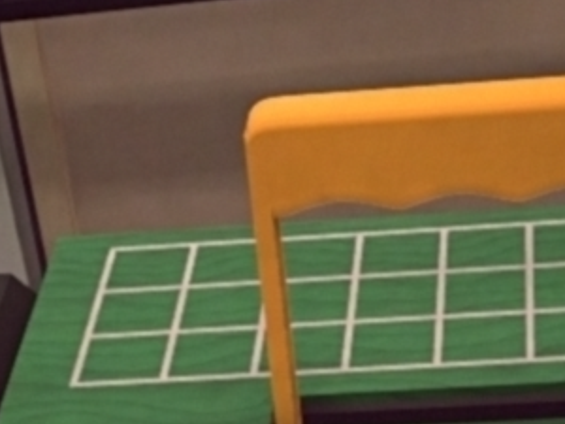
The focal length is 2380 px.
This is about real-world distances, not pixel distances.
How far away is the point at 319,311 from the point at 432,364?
0.036 meters

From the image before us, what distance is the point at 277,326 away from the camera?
48.4 cm

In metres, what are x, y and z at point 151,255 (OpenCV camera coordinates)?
(-0.031, 0.010, 0.570)

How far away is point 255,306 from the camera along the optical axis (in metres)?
0.543

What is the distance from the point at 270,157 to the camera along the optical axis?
18.41 inches

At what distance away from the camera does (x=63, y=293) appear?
0.559 m

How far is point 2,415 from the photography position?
514 mm

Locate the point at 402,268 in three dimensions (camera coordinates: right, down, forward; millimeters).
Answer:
(28, 13, 550)

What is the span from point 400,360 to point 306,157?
68mm

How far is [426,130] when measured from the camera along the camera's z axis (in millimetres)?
462

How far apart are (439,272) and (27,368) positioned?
9.7cm

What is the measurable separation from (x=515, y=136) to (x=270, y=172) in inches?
1.91

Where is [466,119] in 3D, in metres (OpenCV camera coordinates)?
(0.035, -0.018, 0.460)

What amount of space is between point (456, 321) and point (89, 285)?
9.1 cm

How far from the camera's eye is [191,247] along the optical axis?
22.46 inches

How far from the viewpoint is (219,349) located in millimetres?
528

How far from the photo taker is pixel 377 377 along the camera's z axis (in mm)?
510
